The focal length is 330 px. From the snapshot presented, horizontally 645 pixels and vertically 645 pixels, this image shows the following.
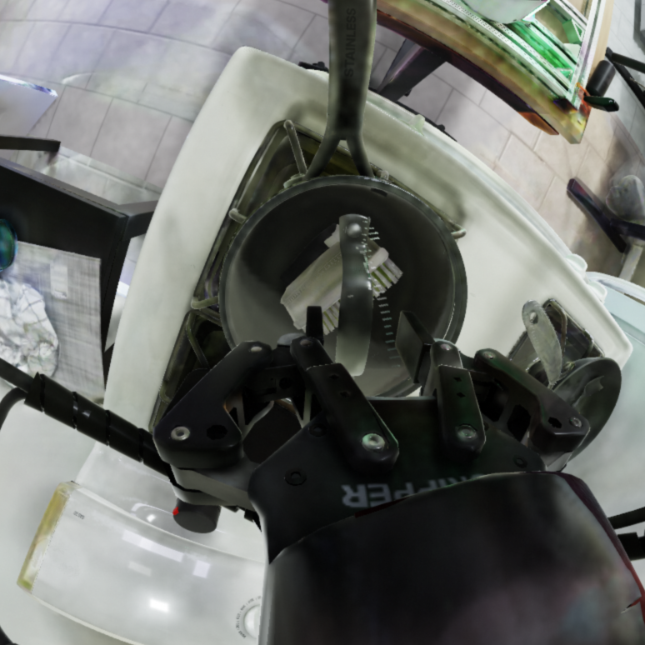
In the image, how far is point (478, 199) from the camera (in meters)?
0.306

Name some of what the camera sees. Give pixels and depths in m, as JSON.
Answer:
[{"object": "stove grate", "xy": [202, 306], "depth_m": 0.298}, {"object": "pot", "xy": [345, 79], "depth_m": 0.146}]

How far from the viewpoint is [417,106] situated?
1.018 metres

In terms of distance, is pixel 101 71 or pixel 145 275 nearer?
pixel 145 275

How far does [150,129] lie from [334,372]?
1.335 metres

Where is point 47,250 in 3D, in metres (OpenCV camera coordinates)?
(-0.499, -0.130, 0.433)

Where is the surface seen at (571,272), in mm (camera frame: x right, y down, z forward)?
(328, -65, 338)

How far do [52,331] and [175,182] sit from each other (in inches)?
18.25

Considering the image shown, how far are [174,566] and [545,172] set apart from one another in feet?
5.761

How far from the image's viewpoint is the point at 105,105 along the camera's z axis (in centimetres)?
90.1

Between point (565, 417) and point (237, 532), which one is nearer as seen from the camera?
point (565, 417)

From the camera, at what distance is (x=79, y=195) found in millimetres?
444

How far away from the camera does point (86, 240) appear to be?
1.460ft

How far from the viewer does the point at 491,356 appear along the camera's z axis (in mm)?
120

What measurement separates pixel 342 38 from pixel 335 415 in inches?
7.32

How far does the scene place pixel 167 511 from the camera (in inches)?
14.80

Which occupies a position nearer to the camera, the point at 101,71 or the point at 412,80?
the point at 412,80

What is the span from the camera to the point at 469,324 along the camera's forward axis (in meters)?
0.370
